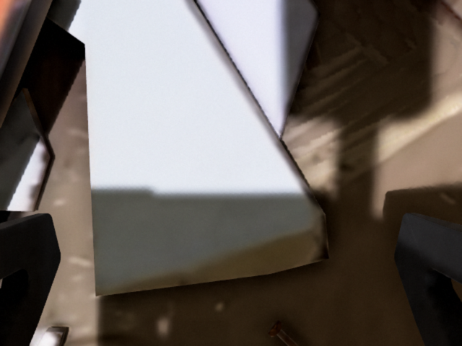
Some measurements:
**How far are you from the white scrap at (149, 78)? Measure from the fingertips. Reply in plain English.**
About 5.0 centimeters from the white scrap at (149, 78).

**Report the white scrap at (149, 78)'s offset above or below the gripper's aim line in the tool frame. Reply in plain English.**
It's 3.3 centimeters up.

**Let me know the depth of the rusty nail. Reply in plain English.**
Looks like 12.6 centimeters.

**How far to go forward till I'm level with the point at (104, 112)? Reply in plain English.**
2.7 centimeters from the fingertips.

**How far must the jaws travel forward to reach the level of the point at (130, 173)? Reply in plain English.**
About 2.3 centimeters, forward only.

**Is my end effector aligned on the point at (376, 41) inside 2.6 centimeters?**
no

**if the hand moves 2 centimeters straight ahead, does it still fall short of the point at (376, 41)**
yes

